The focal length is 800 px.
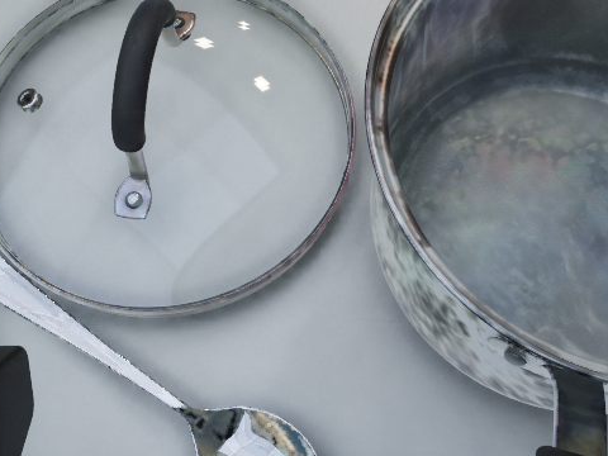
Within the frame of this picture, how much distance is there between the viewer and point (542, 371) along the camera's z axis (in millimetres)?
249

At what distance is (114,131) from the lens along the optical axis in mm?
291

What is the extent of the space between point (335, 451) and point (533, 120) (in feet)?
0.545

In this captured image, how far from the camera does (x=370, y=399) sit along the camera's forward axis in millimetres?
313

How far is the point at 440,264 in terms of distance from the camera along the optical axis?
0.772 feet

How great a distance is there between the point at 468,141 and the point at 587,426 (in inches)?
6.25

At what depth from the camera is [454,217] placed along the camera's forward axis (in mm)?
334

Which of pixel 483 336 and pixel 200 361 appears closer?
pixel 483 336

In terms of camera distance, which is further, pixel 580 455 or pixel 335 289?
pixel 335 289

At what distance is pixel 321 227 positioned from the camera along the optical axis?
0.327 m

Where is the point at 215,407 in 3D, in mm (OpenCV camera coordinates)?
(-34, 70, 312)

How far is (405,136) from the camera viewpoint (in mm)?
344

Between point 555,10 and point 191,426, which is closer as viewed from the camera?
point 191,426

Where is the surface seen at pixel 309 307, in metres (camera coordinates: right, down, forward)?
(0.002, 0.032, 0.327)

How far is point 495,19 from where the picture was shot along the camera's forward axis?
0.326 m

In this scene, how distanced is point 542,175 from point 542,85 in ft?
0.147
